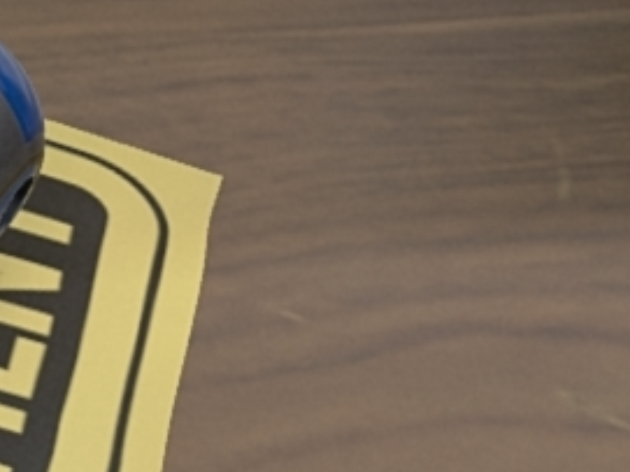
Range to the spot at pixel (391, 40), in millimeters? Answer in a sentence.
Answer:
The camera is separated from the spot at pixel (391, 40) by 544 millimetres.
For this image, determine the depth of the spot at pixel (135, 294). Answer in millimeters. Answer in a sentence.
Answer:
By my estimate, the spot at pixel (135, 294) is 476 millimetres from the camera.
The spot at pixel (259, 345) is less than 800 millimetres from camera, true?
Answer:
yes
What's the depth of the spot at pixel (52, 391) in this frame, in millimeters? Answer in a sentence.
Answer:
The spot at pixel (52, 391) is at a depth of 454 millimetres.
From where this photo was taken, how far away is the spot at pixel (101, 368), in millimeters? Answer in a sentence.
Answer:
The estimated depth of the spot at pixel (101, 368) from the camera is 461 millimetres.
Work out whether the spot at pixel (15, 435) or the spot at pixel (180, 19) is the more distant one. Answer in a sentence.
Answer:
Checking the spot at pixel (15, 435) against the spot at pixel (180, 19), the farther from the camera turns out to be the spot at pixel (180, 19).
